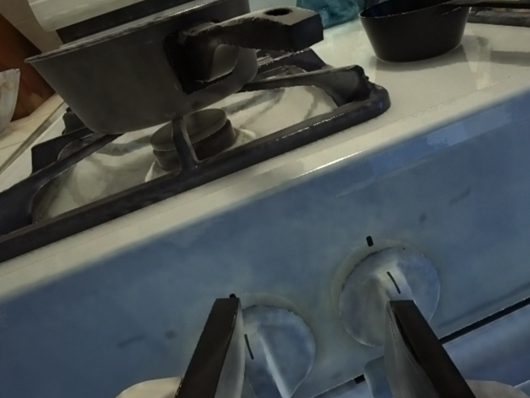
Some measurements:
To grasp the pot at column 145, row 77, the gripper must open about 59 mm.
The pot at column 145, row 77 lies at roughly 222 mm from the camera.
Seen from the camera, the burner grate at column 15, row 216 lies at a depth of 217 mm.
